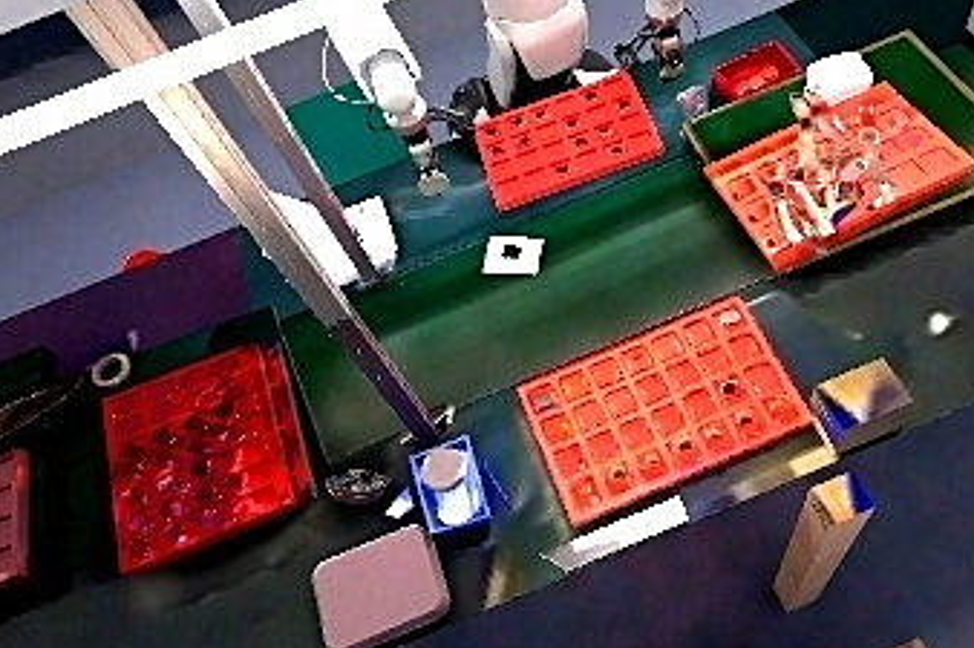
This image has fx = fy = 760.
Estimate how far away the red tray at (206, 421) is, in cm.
143.8
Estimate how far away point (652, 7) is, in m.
1.611
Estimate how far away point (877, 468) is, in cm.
207.6
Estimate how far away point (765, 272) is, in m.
1.566
